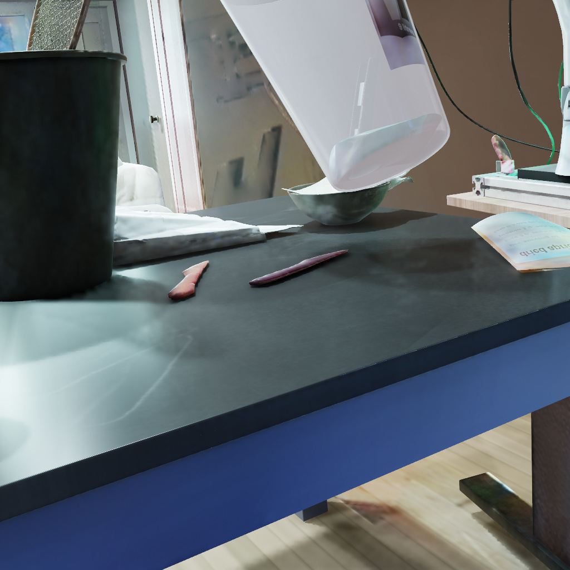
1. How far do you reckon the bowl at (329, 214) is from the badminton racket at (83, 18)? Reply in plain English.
0.481 m
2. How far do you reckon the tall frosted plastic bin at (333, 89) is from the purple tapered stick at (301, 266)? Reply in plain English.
0.214 m
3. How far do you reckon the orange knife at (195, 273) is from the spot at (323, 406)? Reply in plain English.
0.391 m
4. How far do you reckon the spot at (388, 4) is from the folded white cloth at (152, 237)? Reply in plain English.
0.434 m
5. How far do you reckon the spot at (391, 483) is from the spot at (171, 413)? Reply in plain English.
1.400 m
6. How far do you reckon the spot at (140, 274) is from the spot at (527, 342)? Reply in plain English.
0.501 m
